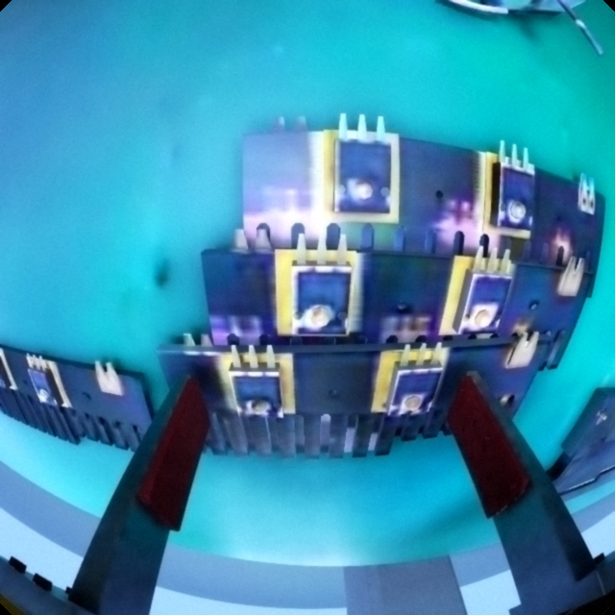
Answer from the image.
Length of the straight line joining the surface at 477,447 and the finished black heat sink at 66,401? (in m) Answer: 0.180
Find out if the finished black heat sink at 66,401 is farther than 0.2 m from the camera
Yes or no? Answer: no
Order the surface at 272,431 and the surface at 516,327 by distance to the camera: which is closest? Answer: surface at 516,327
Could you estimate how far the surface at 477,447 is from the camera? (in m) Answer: 0.071
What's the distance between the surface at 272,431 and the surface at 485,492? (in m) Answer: 0.084
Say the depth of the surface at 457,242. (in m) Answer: 0.090
